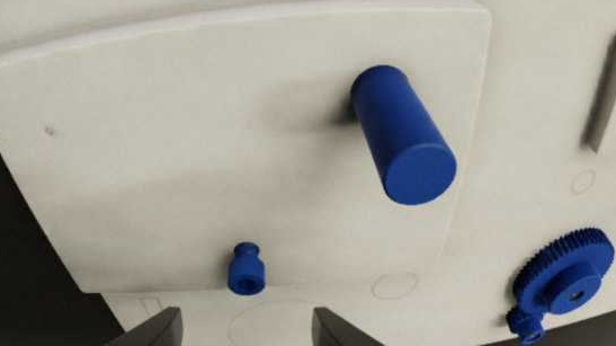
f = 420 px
fingertips to the small blue gear @ [524, 325] = 15.6 centimetres to the right / 6.0 centimetres down / 4.9 centimetres forward.
fingertips to the small blue bolt = 0.0 centimetres to the left / 1.3 centimetres up / 1.3 centimetres forward.
fingertips to point [242, 333] = 0.4 centimetres to the left / 6.3 centimetres down / 6.4 centimetres forward.
gripper lateral delta to the large blue gear @ [567, 275] = 15.8 centimetres to the right.
the large blue gear @ [567, 275] forward offset from fingertips along the approach axis = 3.3 centimetres.
